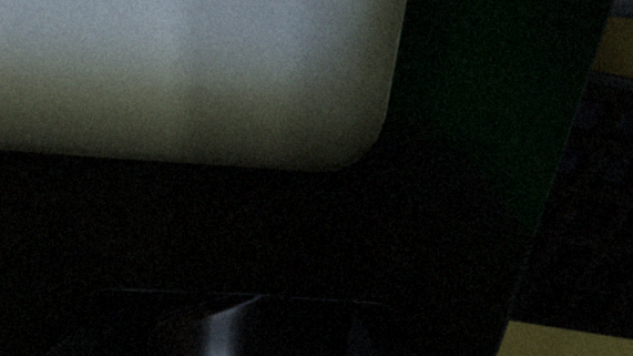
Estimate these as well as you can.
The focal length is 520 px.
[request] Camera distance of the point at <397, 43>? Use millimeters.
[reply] 88 mm.
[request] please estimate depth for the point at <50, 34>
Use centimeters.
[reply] 8.1 cm.
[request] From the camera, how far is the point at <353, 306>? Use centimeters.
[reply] 12.9 cm.
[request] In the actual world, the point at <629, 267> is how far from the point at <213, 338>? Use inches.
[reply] 38.1 in.
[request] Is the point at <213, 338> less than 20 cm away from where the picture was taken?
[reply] Yes.
